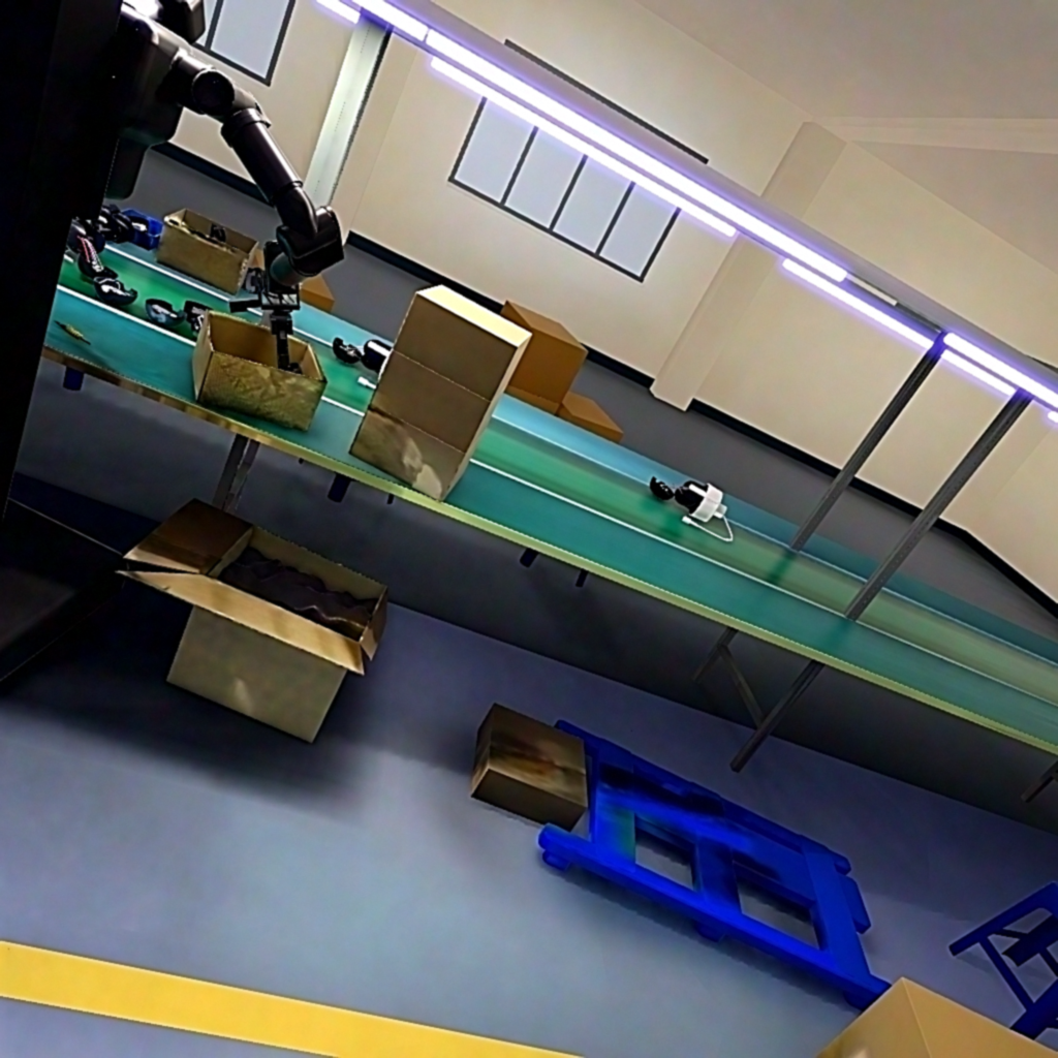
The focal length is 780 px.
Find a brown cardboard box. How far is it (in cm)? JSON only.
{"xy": [284, 612], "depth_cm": 205.2}
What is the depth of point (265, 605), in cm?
203.5
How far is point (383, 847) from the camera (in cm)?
204.6
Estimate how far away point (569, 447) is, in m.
3.067
